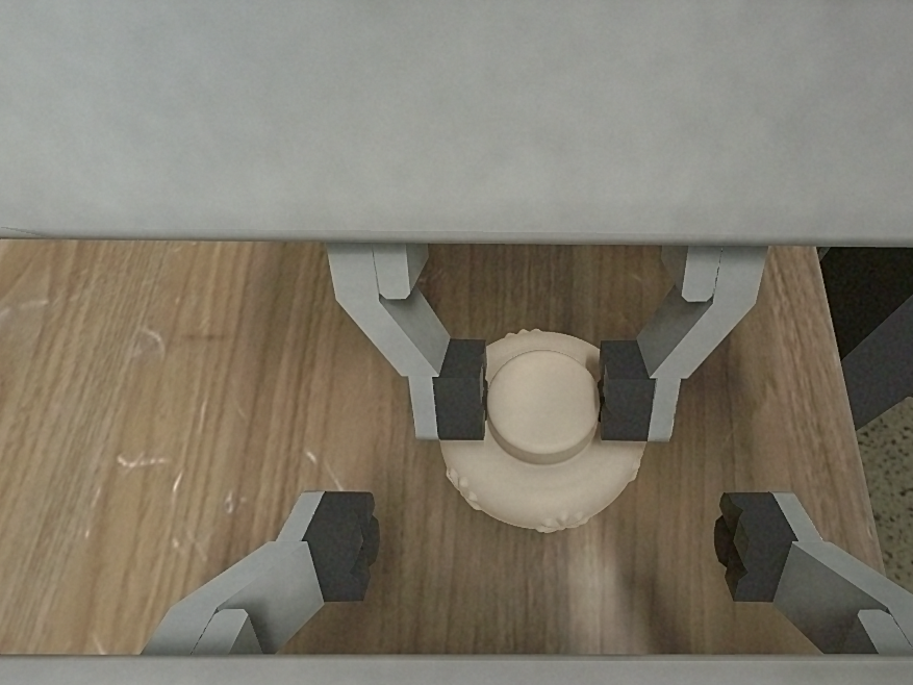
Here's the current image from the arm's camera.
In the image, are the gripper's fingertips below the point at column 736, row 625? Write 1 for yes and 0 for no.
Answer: 0
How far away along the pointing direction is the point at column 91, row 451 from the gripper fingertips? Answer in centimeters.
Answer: 9.0cm
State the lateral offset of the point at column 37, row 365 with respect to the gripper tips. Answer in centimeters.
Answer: 21.9cm to the left
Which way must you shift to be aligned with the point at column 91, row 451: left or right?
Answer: Left
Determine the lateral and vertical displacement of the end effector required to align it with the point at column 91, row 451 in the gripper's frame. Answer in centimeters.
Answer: 18.4cm to the left and 5.0cm down
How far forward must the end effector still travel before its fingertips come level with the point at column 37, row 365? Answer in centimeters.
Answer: 12.2cm
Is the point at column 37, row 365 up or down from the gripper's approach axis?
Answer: Down
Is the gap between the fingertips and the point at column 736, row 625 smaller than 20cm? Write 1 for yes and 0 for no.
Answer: 1
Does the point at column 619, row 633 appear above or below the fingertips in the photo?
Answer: Below
